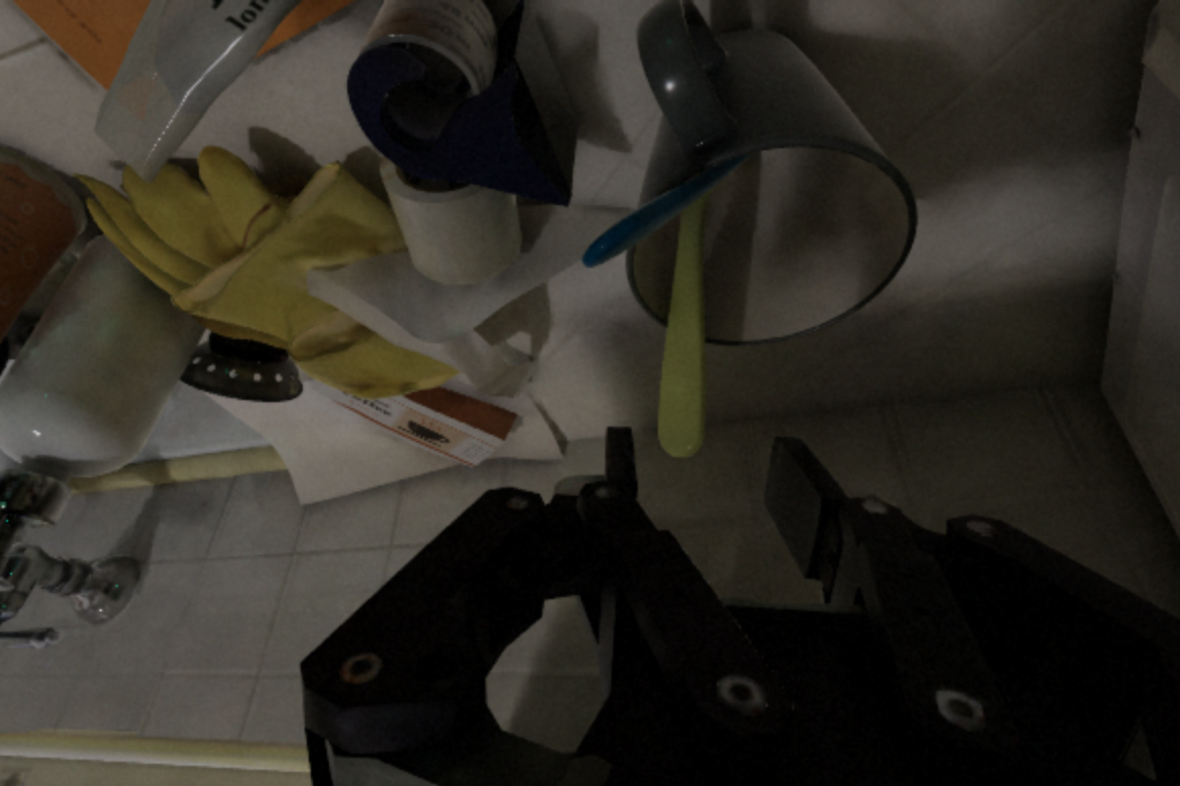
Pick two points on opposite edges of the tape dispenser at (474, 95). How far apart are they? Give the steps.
Physical size ≈ 9.3 cm
Opposite edges: (347, 84), (570, 105)
Size in the image = √((570 − 347)² + (105 − 84)²) = 224 px
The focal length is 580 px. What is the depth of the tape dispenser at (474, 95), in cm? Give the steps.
Depth = focal length × physical size / size in the image = 580 × 9.3 / 224 = 24.1 cm
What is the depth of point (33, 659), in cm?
60.5
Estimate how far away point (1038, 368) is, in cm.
41.9
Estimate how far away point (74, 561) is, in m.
0.580
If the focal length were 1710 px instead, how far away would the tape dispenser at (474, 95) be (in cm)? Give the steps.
Depth = focal length × physical size / size in the image = 1710 × 9.3 / 224 = 71.0 cm
